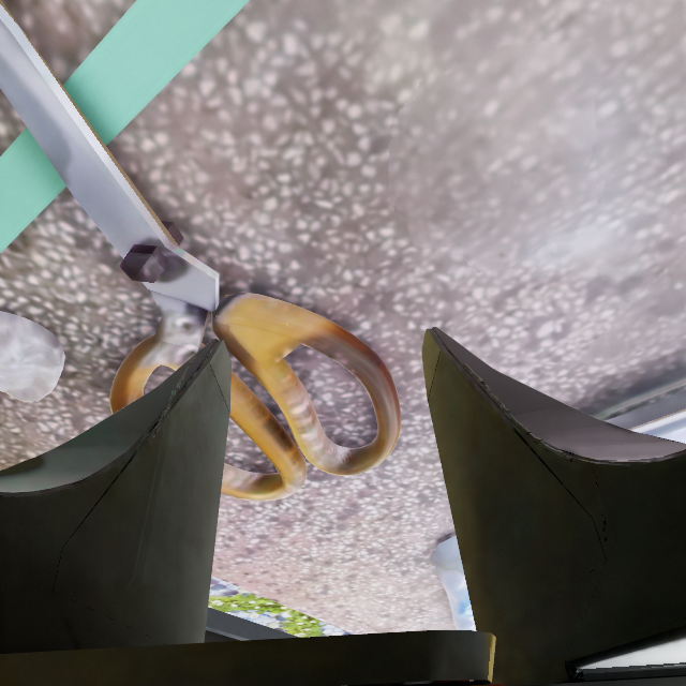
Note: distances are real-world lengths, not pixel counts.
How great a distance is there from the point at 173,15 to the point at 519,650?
0.14 m

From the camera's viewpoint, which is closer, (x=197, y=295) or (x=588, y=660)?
(x=588, y=660)

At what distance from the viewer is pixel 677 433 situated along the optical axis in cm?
23.2

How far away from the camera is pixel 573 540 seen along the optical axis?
70mm

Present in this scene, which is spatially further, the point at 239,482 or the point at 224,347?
the point at 239,482

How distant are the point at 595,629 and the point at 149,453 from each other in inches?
2.55

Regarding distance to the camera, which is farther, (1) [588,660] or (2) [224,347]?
(2) [224,347]

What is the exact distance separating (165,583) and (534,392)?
6.9 centimetres

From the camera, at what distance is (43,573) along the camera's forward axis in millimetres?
61

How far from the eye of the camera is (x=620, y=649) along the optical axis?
62mm

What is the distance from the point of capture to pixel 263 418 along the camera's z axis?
223mm

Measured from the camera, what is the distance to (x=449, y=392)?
4.96 inches

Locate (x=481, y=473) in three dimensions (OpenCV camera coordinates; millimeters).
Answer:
(25, 23, 107)

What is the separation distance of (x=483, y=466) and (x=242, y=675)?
0.08 m

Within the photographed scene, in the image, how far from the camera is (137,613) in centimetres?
8.6

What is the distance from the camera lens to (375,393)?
21.1 cm

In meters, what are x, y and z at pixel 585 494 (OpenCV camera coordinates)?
(0.027, 0.017, 0.066)

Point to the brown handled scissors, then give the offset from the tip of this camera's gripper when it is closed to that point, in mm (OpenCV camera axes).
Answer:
(86,175), offset (-58, -37, -1)
